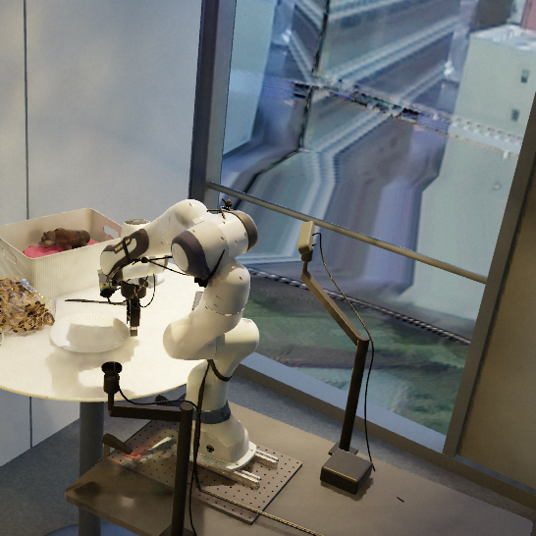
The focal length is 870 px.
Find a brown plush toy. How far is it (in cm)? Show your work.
Location: (54, 238)
Edges: (42, 237), (89, 241)
Size in the image = √((89 − 42)² + (241 − 237)²) = 47 px
Physical size ≈ 15.2 cm
Depth = focal length × physical size / size in the image = 870 × 15.2 / 47 = 281.4 cm
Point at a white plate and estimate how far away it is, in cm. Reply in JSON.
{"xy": [111, 328], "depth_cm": 260.8}
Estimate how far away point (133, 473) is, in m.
2.353
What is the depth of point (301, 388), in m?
4.333
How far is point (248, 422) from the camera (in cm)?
263.9
